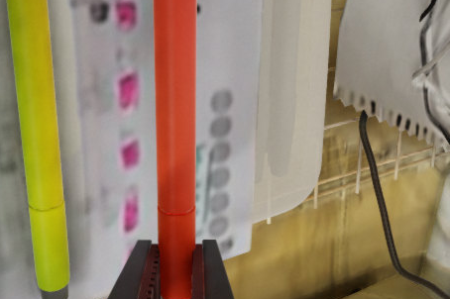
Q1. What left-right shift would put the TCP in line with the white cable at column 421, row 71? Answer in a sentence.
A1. The side-to-side move that centers the gripper on the white cable at column 421, row 71 is 14.5cm right.

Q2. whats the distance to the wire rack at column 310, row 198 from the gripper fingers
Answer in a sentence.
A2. Measured at the fingertips, my distance to the wire rack at column 310, row 198 is 19.6cm.

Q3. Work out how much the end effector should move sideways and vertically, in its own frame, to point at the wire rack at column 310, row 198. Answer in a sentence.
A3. The sideways and vertical offset from the gripper's axis to the wire rack at column 310, row 198 is 8.0cm right and 2.1cm down.

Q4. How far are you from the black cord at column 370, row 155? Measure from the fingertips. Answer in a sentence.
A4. The black cord at column 370, row 155 lies roughly 20.5cm from the fingertips.

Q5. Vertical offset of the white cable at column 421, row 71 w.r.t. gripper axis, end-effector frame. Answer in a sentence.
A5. To line the gripper up with the white cable at column 421, row 71 in its own frame, it must move 6.1cm up.

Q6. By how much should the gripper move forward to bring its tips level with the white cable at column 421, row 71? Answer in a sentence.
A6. Depth-wise, along the approach, the white cable at column 421, row 71 lies in front of the fingers by 16.6cm.

